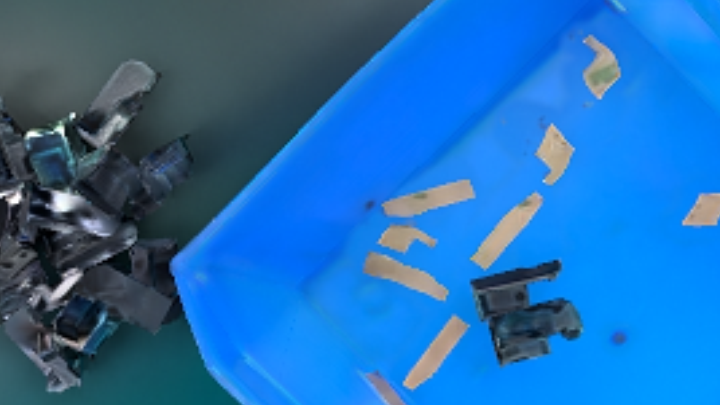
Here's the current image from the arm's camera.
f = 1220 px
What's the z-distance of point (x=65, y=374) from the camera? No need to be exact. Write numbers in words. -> thirty centimetres
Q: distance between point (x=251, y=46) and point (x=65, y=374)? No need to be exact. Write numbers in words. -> nine centimetres
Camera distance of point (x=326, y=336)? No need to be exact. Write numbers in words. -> twenty-nine centimetres
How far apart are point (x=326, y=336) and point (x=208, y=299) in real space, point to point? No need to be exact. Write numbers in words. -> five centimetres
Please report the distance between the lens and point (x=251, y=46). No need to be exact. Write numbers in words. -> twenty-nine centimetres
